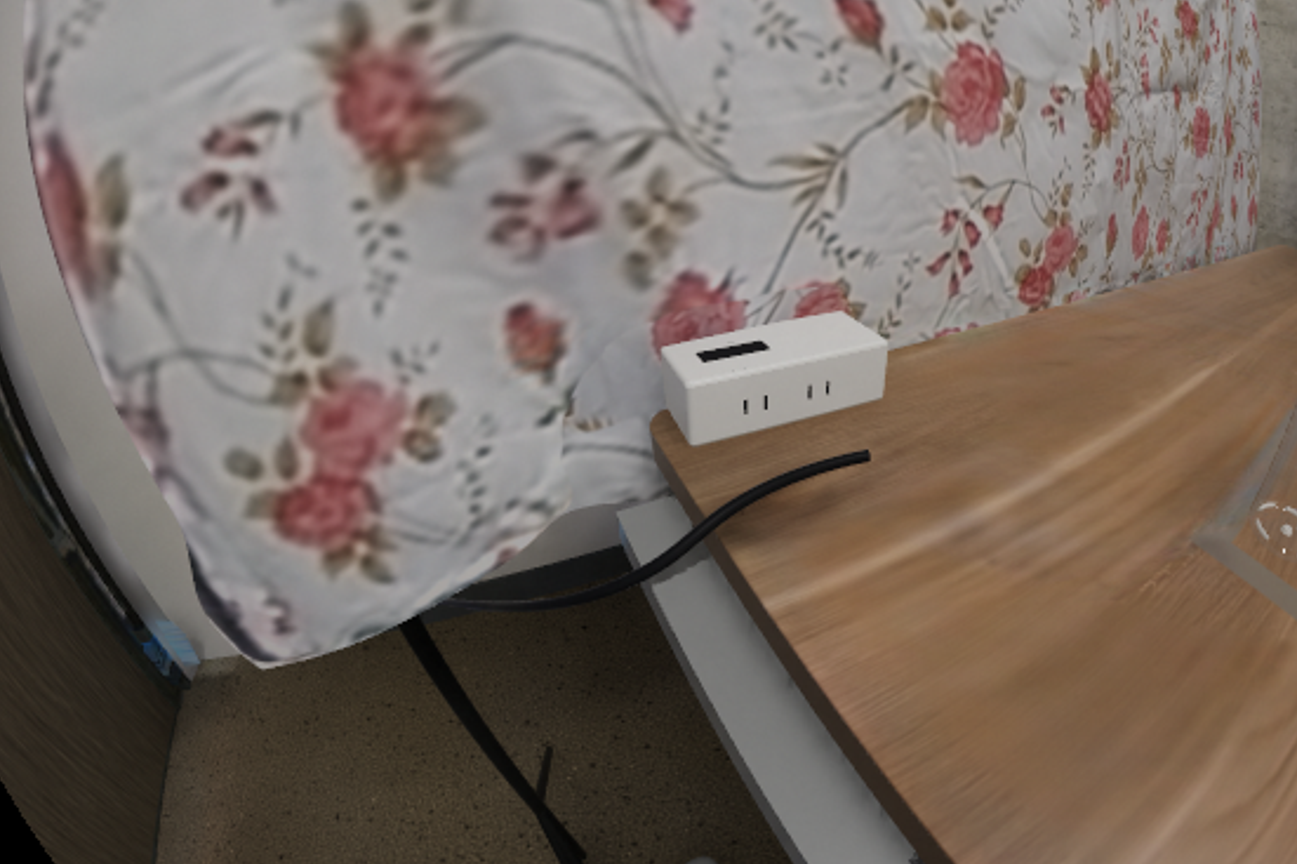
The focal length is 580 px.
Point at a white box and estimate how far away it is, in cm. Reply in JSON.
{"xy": [832, 366], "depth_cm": 33.1}
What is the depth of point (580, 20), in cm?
23.6
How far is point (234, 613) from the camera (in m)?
0.206
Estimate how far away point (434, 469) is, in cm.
27.8
